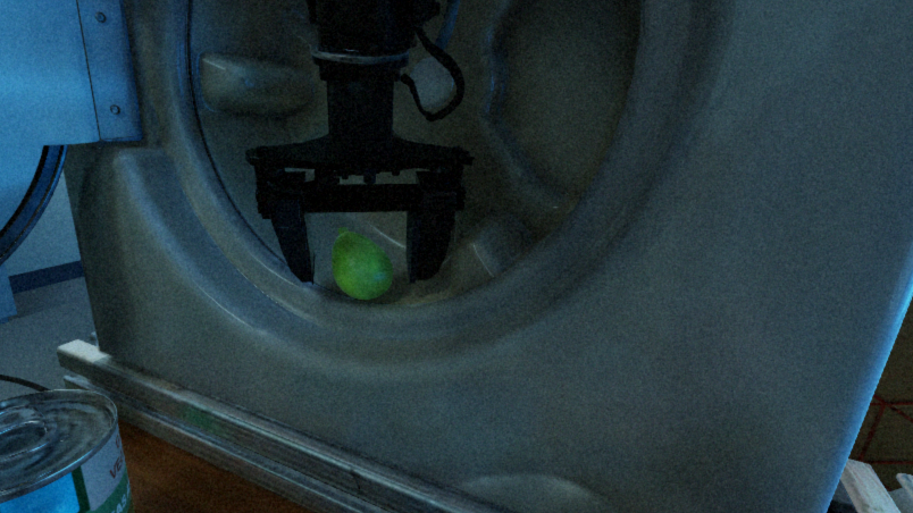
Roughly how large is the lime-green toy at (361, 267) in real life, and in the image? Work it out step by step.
Actual size ≈ 3.4 cm
Edge pixels: (331, 254), (391, 280)
Apparent size = √((391 - 331)² + (280 - 254)²) = 65 px
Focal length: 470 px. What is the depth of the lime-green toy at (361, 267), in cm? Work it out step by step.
Distance from the camera = focal length · actual size / apparent size = 470 · 3.4 / 65 = 24.6 cm
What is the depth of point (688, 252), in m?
0.139
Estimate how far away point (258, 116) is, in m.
0.313
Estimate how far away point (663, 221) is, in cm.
14.0
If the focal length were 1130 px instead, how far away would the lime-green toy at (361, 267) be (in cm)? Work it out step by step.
Distance from the camera = focal length · actual size / apparent size = 1130 · 3.4 / 65 = 59.1 cm
